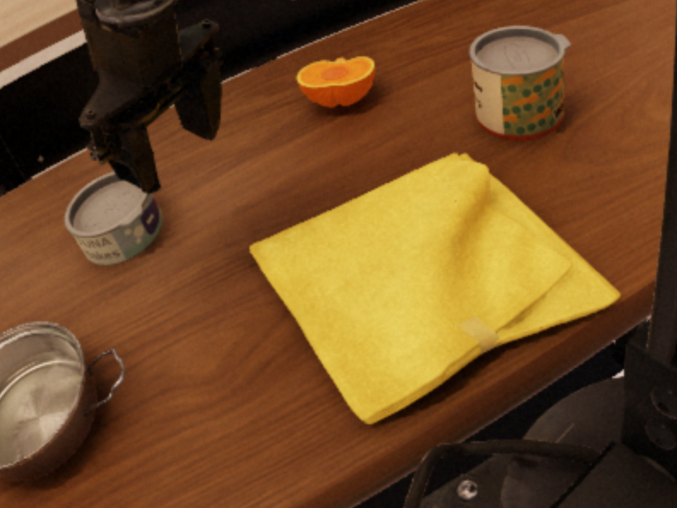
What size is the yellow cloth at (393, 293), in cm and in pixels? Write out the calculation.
Physical span ≈ 15.4 cm
Opposite edges: (306, 337), (541, 219)
Span in the image = sqrt((541 - 306)^2 + (337 - 219)^2) = 263 px
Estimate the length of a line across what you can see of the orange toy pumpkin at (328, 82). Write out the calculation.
Physical span ≈ 5.7 cm
Opposite edges: (299, 86), (374, 78)
Span in the image = sqrt((374 - 299)^2 + (86 - 78)^2) = 75 px
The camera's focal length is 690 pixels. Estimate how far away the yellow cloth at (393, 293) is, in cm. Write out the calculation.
Depth = focal length * physical span / span in the image = 690 * 15.4 / 263 = 40.4 cm
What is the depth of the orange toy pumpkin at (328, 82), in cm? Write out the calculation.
Depth = focal length * physical span / span in the image = 690 * 5.7 / 75 = 52.4 cm
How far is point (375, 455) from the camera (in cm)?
32.0
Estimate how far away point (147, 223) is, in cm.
43.2
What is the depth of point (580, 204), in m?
0.417
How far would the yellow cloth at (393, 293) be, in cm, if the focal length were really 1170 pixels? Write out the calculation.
Depth = focal length * physical span / span in the image = 1170 * 15.4 / 263 = 68.5 cm
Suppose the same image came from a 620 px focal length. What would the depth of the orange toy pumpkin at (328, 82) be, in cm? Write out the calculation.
Depth = focal length * physical span / span in the image = 620 * 5.7 / 75 = 47.1 cm
